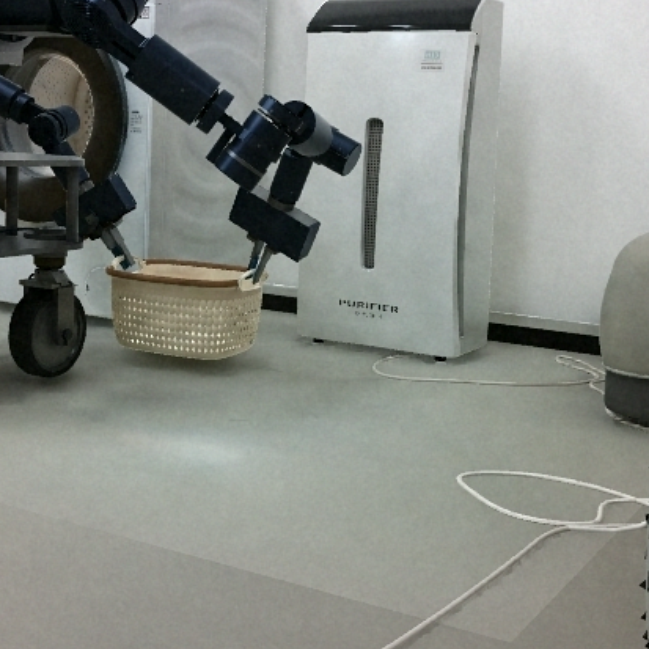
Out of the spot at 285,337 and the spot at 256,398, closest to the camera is the spot at 256,398.
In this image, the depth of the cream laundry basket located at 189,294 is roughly 2.13 meters.
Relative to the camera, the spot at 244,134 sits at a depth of 1.74 meters.
